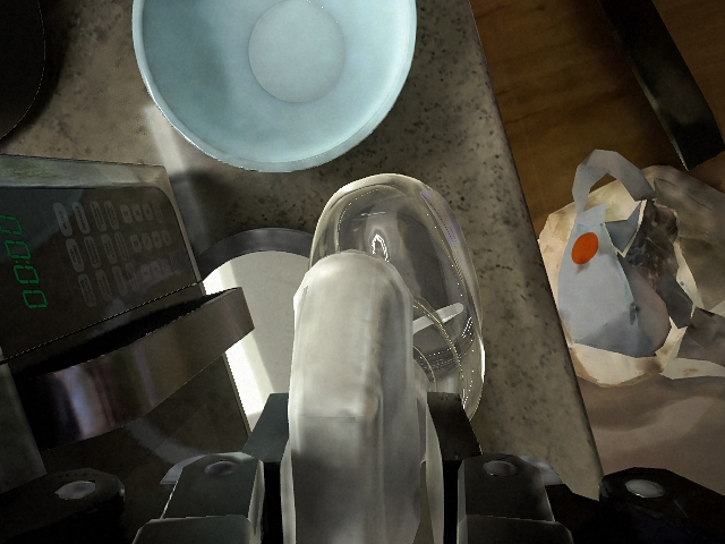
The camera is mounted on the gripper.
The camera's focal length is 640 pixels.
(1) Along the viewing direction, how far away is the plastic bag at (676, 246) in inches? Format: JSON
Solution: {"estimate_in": 38.9}
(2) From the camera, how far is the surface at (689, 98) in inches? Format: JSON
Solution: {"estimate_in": 44.0}
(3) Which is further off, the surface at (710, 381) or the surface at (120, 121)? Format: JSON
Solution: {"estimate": "surface at (710, 381)"}
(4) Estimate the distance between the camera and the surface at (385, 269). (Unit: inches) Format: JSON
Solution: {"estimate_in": 5.0}
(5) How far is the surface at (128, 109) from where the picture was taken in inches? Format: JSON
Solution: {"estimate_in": 20.0}
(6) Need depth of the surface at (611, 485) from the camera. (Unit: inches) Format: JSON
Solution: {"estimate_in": 3.4}
